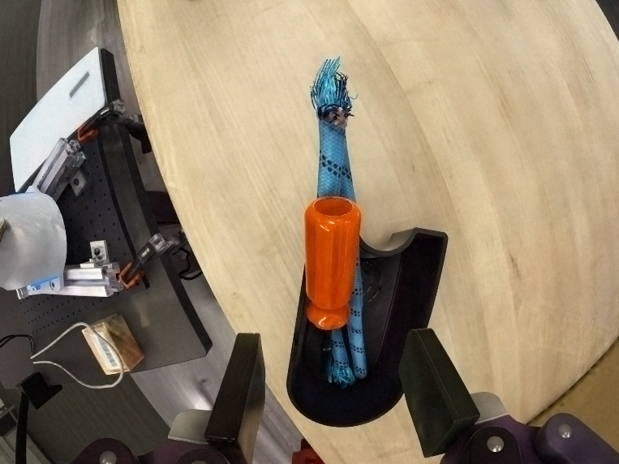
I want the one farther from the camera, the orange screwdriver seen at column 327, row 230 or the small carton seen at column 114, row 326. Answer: Farther: the small carton
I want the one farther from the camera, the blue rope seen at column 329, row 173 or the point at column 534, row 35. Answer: Farther: the point at column 534, row 35
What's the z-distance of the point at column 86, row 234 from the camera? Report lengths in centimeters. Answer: Depth: 36.1 cm.
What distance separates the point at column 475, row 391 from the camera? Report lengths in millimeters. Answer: About 255 mm.
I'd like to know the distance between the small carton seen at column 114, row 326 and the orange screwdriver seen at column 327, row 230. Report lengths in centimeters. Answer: 43.1 cm or so.
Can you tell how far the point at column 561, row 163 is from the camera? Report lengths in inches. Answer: Roughly 8.8 in from the viewpoint.
